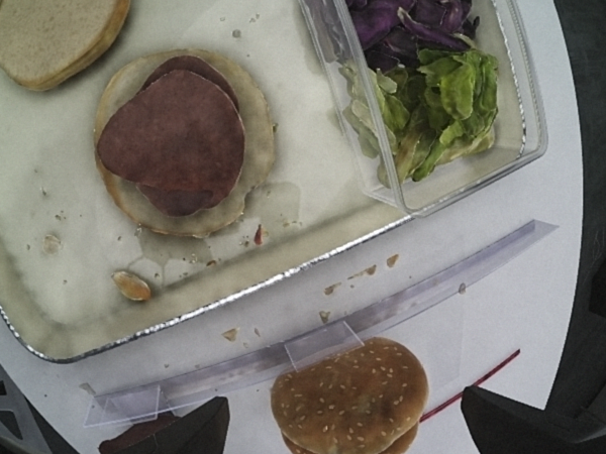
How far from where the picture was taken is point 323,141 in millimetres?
172

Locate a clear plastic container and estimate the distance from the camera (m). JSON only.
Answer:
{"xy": [358, 107], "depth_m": 0.140}

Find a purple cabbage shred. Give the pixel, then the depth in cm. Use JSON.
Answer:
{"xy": [377, 19], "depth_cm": 14.5}

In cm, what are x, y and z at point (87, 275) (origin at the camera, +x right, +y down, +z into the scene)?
(-12.2, 2.8, 14.9)

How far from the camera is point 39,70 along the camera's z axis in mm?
103

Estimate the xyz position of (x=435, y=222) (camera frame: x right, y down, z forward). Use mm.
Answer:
(94, -3, 212)

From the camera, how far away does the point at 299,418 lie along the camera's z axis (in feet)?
0.447

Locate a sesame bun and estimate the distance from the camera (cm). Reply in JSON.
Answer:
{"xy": [331, 415], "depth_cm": 13.2}

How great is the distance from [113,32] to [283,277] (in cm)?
15.2

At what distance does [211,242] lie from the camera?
0.547 feet

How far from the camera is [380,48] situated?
15.8 cm

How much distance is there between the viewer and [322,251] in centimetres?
16.6

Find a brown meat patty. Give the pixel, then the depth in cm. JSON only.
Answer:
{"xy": [169, 154], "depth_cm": 12.5}

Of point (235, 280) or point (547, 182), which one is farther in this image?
point (547, 182)

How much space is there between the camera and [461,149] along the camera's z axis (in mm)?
182

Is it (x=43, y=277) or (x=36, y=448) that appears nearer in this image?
(x=43, y=277)

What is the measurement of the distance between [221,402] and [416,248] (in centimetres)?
16.6

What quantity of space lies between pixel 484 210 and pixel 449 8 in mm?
155

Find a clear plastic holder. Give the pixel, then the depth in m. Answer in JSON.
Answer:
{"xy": [416, 295], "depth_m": 0.203}

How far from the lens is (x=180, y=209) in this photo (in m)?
0.134

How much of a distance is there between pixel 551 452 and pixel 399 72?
18.9cm

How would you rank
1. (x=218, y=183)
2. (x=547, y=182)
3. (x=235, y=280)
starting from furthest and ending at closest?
(x=547, y=182) > (x=235, y=280) > (x=218, y=183)
